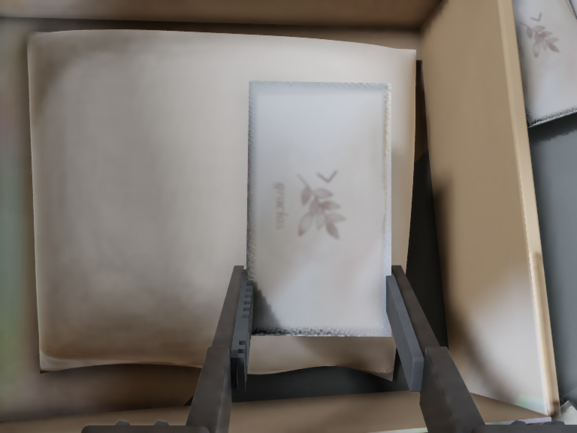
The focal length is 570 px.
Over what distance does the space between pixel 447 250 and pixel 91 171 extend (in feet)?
0.60

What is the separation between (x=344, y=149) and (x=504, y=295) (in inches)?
4.28

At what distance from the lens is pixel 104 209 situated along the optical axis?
9.41 inches

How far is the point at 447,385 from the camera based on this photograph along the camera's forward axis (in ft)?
0.46

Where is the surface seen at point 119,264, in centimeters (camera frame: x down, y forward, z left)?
(2.0, 23.6, 7.0)

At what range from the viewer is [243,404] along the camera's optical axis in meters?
0.29

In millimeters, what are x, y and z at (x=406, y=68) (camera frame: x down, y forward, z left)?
(-76, 295, -61)

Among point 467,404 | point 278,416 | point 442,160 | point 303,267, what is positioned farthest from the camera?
point 442,160

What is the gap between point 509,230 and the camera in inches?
9.80

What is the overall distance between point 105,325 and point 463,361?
0.575ft

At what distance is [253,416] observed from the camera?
255mm

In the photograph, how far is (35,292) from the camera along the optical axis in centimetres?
28.7

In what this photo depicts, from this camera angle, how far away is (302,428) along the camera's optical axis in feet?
0.74

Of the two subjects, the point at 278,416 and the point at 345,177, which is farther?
the point at 278,416

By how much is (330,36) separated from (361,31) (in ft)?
0.06

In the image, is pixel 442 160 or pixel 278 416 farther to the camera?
pixel 442 160

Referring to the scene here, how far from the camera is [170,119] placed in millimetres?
249
